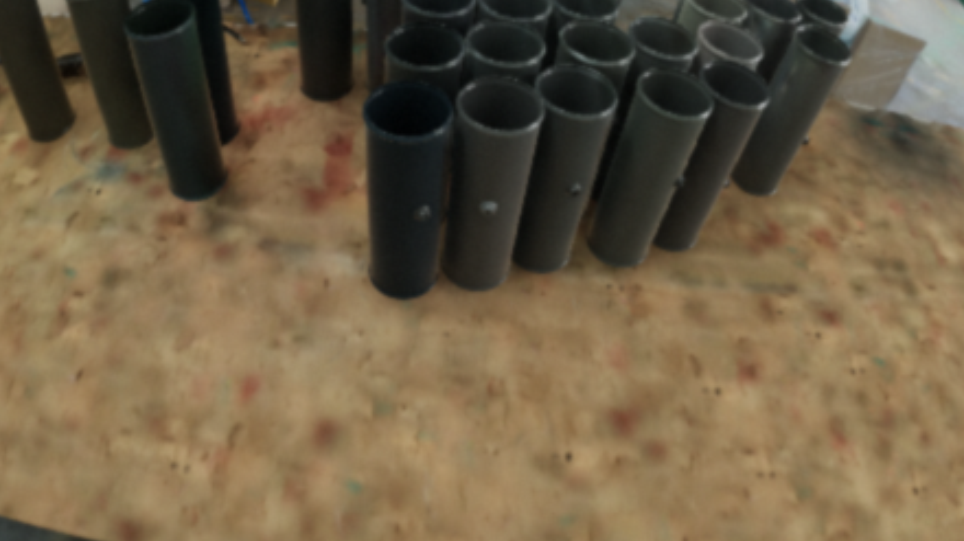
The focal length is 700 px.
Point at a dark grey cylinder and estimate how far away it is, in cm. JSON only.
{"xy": [678, 121], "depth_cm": 72.6}
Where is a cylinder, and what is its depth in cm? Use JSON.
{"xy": [180, 101], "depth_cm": 74.6}
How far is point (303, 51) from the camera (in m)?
0.96
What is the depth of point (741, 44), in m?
0.88
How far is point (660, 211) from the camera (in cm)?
85.2
